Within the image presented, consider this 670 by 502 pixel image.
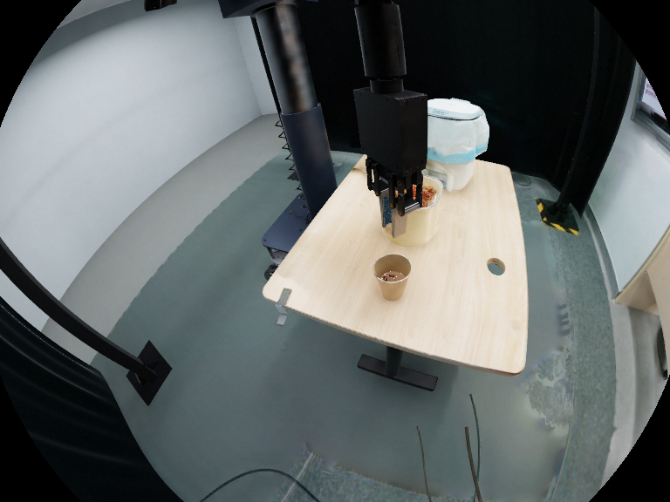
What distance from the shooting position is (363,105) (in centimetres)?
26.5

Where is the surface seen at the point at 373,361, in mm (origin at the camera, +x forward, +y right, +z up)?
(932, 159, -452)

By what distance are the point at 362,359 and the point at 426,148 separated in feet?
2.931

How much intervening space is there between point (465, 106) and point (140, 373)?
1.869 m

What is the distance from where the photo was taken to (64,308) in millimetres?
573

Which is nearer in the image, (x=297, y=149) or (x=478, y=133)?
(x=478, y=133)

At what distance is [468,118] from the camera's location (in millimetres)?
518

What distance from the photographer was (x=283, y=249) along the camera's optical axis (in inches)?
44.69

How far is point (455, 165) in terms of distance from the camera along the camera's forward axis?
63.0 cm

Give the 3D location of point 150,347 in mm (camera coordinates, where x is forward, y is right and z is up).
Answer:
(1139, -1139, -595)

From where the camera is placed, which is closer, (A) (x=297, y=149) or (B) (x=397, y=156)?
(B) (x=397, y=156)

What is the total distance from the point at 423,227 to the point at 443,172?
10.54 inches

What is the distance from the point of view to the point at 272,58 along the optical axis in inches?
24.18

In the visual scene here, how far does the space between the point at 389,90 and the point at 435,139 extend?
45.9cm

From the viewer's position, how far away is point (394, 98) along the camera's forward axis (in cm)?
20.8

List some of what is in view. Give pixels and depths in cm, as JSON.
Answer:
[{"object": "container", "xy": [429, 181], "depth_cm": 56.0}, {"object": "brown paper cup", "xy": [404, 270], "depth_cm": 48.3}]

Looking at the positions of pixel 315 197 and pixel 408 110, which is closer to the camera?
pixel 408 110

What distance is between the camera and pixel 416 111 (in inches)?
8.61
